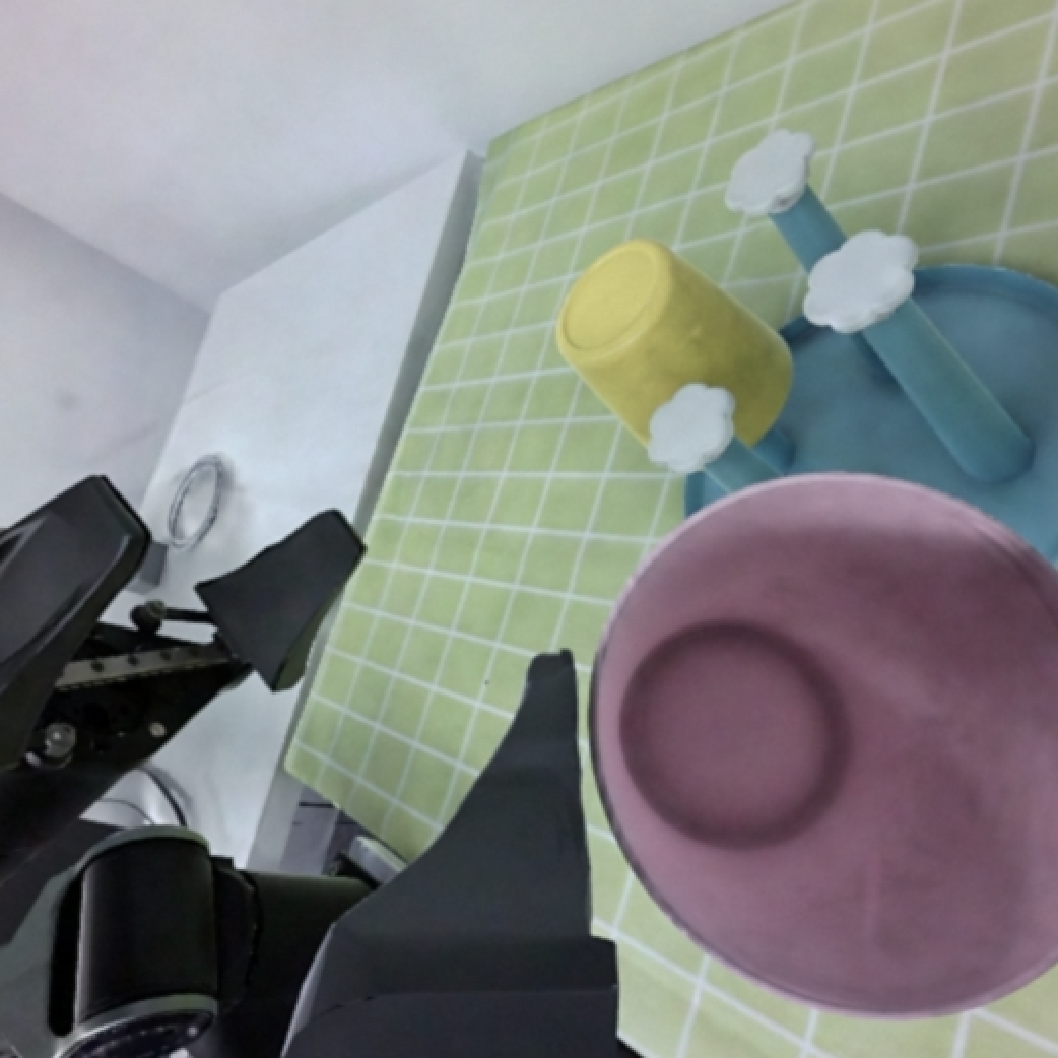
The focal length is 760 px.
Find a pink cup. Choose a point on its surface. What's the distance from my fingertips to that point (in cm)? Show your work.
Where the fingertips would meet: at (824, 693), depth ≈ 11.9 cm
Pink cup: at (807, 725), depth ≈ 18.3 cm
Forward = object depth - fingertip depth = 18.3 - 11.9 = 6.4 cm
Right of the fingertips ≈ 2.4 cm
Down from the fingertips ≈ 1.8 cm
Total distance = √(forward² + right² + down²) = √(6.4² + 2.4² + 1.8²) = 7.1 cm
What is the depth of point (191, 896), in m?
0.373
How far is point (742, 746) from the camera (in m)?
0.183
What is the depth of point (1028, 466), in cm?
29.7
